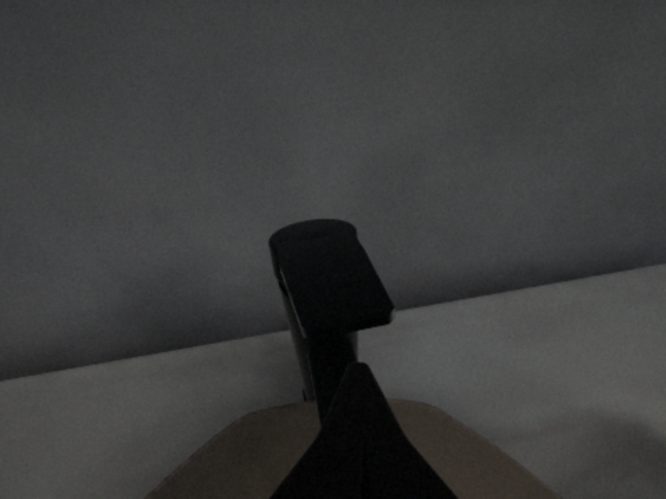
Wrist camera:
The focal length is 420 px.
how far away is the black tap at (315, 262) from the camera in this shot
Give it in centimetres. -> Depth: 16.8cm.
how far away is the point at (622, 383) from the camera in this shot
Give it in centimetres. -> Depth: 32.6cm.
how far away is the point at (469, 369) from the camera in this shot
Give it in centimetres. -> Depth: 33.9cm.
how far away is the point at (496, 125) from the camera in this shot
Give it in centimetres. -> Depth: 28.0cm.
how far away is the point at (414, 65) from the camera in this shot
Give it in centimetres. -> Depth: 24.0cm.
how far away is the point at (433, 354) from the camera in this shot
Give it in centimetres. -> Depth: 34.9cm.
